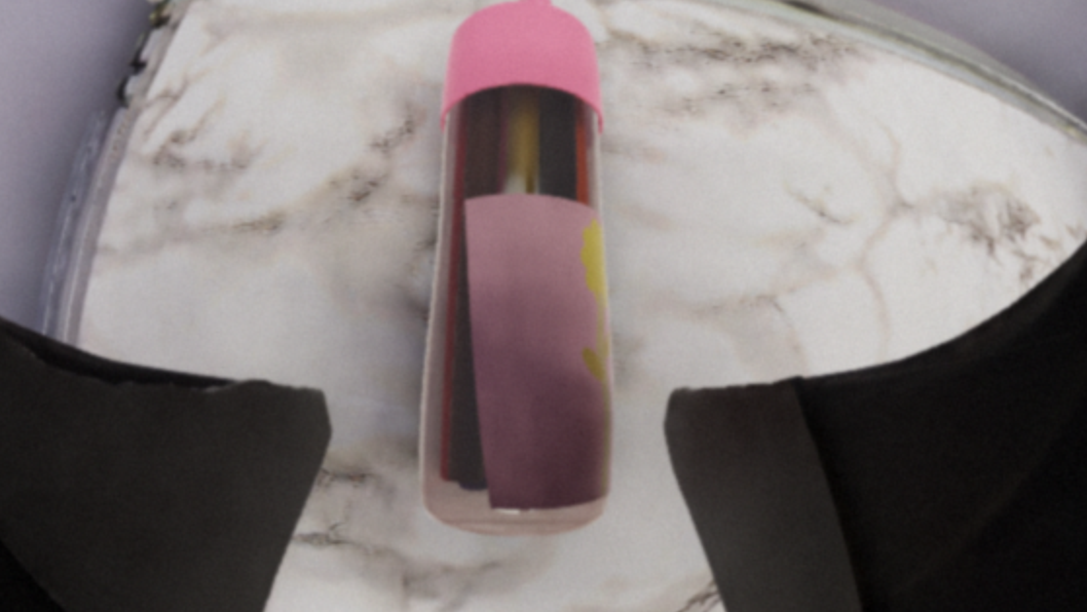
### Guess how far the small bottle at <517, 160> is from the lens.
99 millimetres.

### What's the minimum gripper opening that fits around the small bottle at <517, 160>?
37 millimetres.

